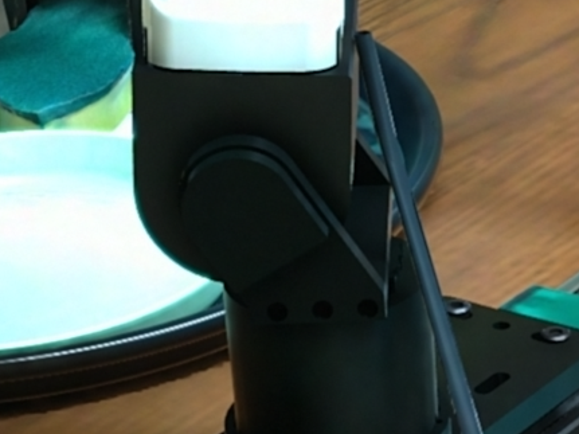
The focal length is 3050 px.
Q1. Is the spot at pixel (292,172) at less than 40 cm from the camera? Yes or no?
A1. No

Q2. Which is the closer of the two, the spot at pixel (309,93) or the spot at pixel (10,422)? Answer in a sentence.
A2. When the spot at pixel (309,93) and the spot at pixel (10,422) are compared by distance to the camera, the closer is the spot at pixel (309,93).

Q3. What is the distance between the camera and the spot at pixel (97,191)? Measure in cm. Answer in a sentence.
A3. The distance between the camera and the spot at pixel (97,191) comes out to 120.7 cm.

Q4. Compute the depth of the spot at pixel (2,284) in camera coordinates. Measure in cm. Answer in a sentence.
A4. The spot at pixel (2,284) has a depth from the camera of 113.7 cm.

